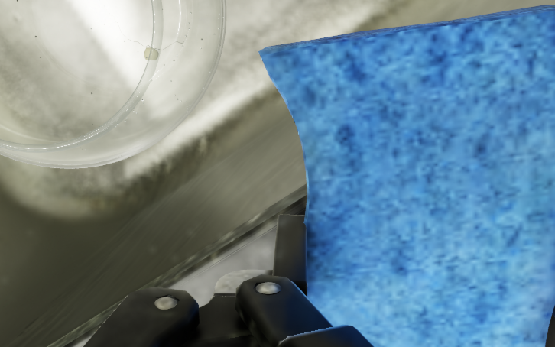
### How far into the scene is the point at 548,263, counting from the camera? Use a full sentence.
The point at 548,263 appears at a camera distance of 0.15 m.

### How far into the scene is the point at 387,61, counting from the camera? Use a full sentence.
The point at 387,61 appears at a camera distance of 0.14 m.

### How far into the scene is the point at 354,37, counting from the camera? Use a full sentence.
The point at 354,37 appears at a camera distance of 0.15 m.

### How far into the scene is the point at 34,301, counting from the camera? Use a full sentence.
The point at 34,301 appears at a camera distance of 0.24 m.

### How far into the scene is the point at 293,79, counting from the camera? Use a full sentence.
The point at 293,79 appears at a camera distance of 0.15 m.

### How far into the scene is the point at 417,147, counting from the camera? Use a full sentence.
The point at 417,147 appears at a camera distance of 0.15 m.

